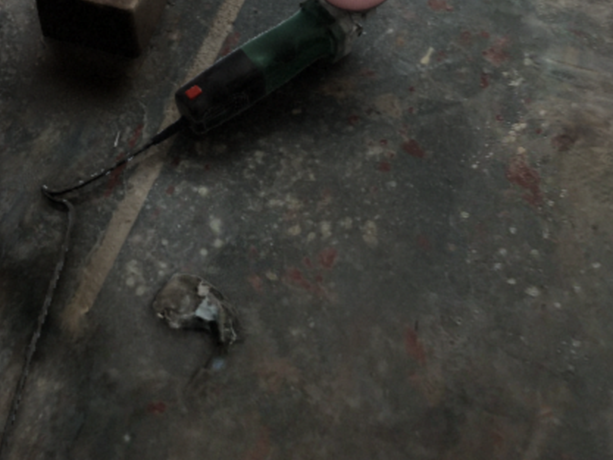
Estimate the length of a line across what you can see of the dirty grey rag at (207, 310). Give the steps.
Physical size ≈ 10.7 cm
Edge pixels: (163, 285), (238, 329)
Apparent size = √((238 − 163)² + (329 − 285)²) = 87 px
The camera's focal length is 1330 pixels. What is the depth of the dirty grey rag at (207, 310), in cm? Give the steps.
Distance from the camera = focal length × physical size ÷ apparent size = 1330 × 10.7 ÷ 87 = 163.6 cm
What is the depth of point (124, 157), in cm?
168.0
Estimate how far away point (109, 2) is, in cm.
169.2
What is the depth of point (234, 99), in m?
1.684
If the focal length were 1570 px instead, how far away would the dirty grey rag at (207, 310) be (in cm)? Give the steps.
Distance from the camera = focal length × physical size ÷ apparent size = 1570 × 10.7 ÷ 87 = 193.1 cm
